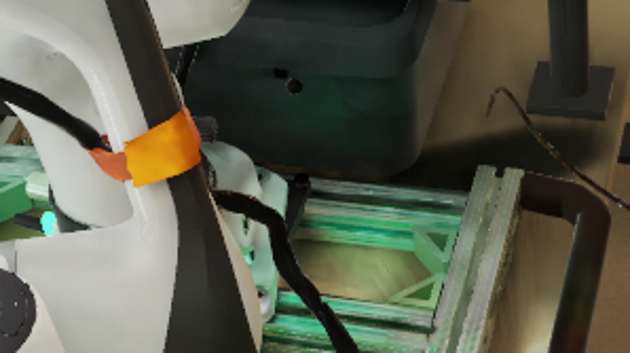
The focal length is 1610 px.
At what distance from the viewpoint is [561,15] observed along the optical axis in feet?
4.52

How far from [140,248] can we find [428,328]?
1.696 ft

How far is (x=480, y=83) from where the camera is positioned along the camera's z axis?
1489 mm

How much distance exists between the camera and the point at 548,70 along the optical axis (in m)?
1.47

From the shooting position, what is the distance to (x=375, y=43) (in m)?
1.23

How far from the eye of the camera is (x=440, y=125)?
1456mm

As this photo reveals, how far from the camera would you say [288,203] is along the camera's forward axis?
4.397 ft

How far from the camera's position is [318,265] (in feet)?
4.44

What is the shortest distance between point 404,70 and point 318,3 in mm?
87

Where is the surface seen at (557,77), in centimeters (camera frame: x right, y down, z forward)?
(21.3, -8.8, 143.2)

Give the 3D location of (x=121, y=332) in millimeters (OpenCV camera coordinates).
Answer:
(-92, 74, 764)

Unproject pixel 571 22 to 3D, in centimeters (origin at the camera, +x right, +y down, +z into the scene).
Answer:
(21.8, -13.1, 138.1)

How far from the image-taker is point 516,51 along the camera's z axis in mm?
1514

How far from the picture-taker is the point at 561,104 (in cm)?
143.8

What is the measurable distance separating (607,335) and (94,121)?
1318mm

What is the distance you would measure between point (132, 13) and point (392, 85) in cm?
56.6
